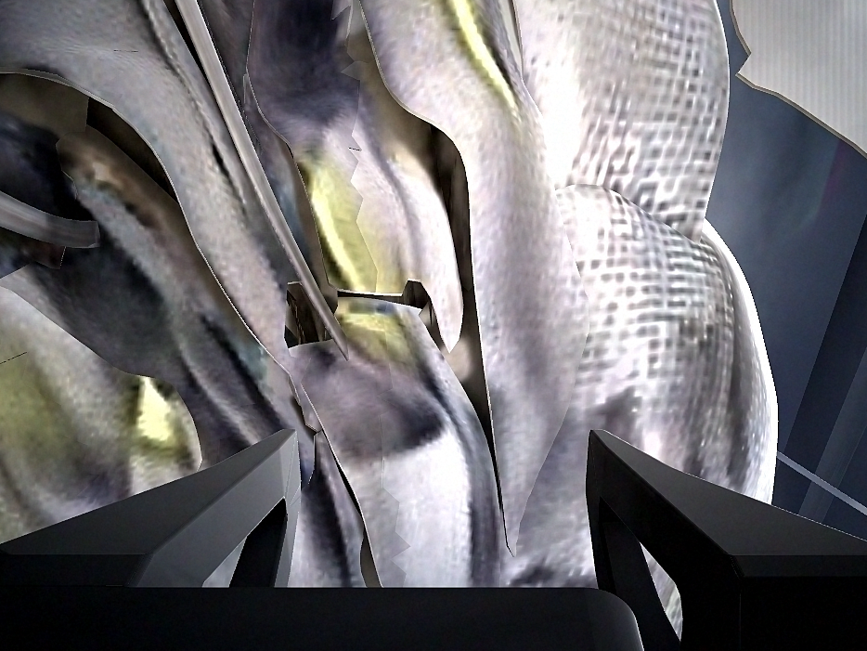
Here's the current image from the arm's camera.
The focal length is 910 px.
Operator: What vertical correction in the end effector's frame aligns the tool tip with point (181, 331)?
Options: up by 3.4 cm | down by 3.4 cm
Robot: down by 3.4 cm
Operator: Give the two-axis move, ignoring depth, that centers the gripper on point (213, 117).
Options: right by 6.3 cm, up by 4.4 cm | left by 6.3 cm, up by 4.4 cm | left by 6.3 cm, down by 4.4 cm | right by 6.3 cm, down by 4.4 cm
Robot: left by 6.3 cm, up by 4.4 cm
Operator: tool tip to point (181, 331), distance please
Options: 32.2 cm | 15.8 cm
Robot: 15.8 cm
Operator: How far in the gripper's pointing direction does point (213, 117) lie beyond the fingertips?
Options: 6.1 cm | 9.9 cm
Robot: 9.9 cm
